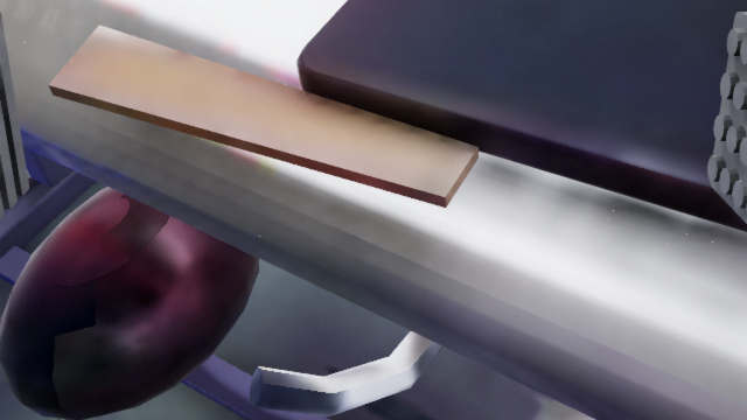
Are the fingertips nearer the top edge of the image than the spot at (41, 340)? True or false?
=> True.
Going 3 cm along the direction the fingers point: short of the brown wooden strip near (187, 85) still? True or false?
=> true
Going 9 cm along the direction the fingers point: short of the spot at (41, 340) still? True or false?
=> true
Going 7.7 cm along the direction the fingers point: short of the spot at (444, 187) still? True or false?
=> false
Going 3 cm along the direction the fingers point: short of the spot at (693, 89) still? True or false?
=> true
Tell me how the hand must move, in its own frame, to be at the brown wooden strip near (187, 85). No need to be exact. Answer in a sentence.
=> The fingertips will meet the brown wooden strip near (187, 85) after a gripper-frame move of 4 cm to the left, 2 cm down and 7 cm forward.
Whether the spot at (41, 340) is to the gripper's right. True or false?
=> false
